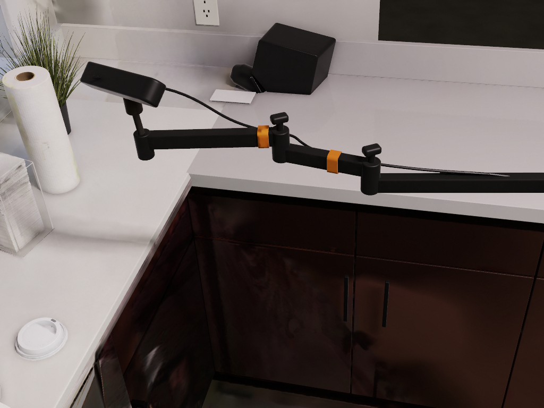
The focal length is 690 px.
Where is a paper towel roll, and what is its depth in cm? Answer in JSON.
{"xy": [24, 99], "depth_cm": 141.8}
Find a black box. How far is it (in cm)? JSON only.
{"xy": [286, 68], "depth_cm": 185.4}
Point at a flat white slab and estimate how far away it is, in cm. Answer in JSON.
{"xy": [229, 96], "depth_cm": 189.1}
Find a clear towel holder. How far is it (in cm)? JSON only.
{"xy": [18, 193], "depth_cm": 136.1}
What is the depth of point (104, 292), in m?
1.320
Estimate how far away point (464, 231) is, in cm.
156.5
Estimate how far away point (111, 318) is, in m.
1.283
